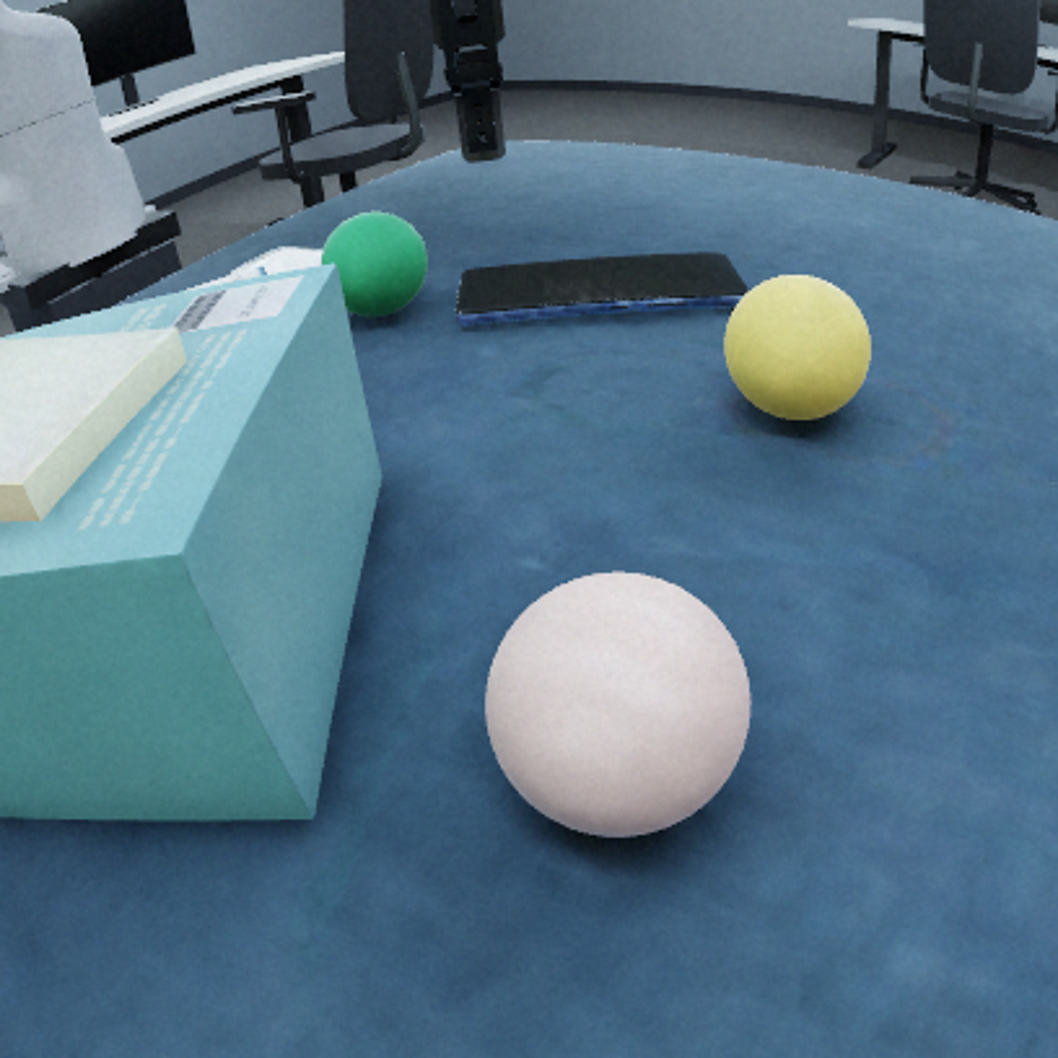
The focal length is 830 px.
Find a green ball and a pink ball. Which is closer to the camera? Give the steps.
Green ball: at (364, 260), depth ≈ 41.6 cm
Pink ball: at (657, 717), depth ≈ 16.9 cm
Compare the depths: 16.9 < 41.6
Answer: pink ball
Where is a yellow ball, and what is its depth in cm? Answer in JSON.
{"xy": [815, 372], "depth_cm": 30.6}
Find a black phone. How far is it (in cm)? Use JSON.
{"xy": [589, 286], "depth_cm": 44.5}
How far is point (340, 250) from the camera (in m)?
0.416
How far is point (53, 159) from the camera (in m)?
0.553
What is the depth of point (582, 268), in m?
0.468
